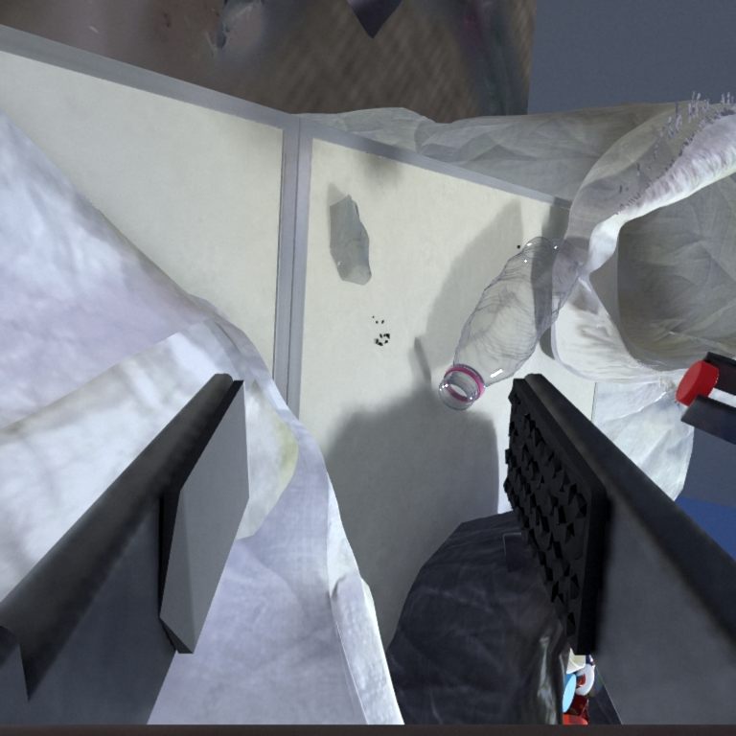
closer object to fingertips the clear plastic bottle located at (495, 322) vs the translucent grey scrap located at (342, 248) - the translucent grey scrap
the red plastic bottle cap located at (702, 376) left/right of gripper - right
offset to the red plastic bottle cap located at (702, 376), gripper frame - right 208 millimeters; down 75 millimeters; forward 293 millimeters
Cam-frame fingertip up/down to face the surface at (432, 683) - down
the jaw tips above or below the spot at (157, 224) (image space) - below
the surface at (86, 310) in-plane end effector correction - left 100 millimeters; up 3 millimeters
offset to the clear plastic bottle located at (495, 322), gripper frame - right 92 millimeters; down 58 millimeters; forward 376 millimeters
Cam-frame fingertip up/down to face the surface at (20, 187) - up
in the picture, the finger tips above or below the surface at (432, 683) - above
